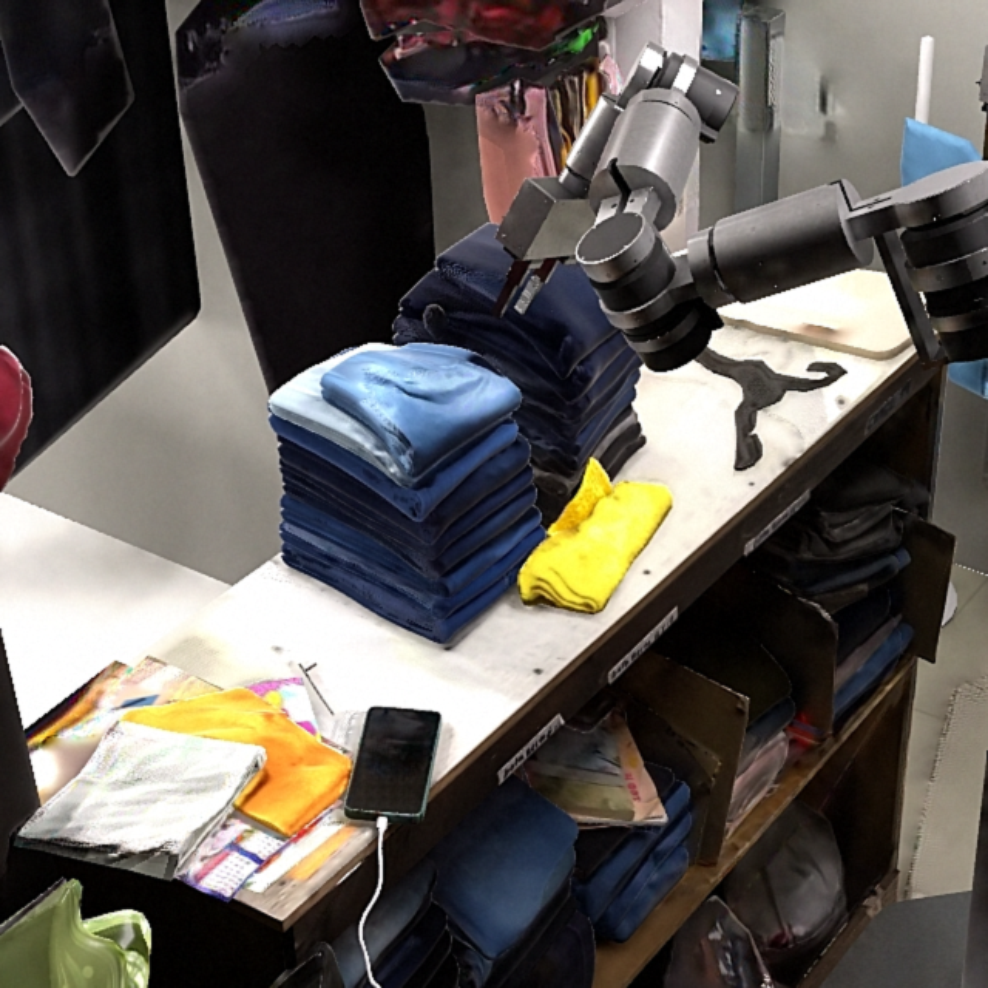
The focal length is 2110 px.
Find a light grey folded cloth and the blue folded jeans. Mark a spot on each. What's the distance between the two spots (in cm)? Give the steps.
Light grey folded cloth: pixel (108, 815), depth ≈ 202.6 cm
Blue folded jeans: pixel (386, 392), depth ≈ 220.8 cm
Difference in the image plane ≈ 48.8 cm
Depth difference = 220.8 - 202.6 = 18.2 cm
Straight-line distance = sqrt(difference in the image plane^2 + depth difference^2) = sqrt(48.8^2 + 18.2^2) = 52.1 cm
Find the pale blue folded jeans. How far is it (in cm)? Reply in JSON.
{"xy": [297, 403], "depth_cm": 224.8}
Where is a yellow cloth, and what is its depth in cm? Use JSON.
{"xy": [587, 564], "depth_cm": 236.1}
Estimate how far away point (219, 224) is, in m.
3.273
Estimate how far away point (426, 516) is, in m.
2.211
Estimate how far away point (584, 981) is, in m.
2.519
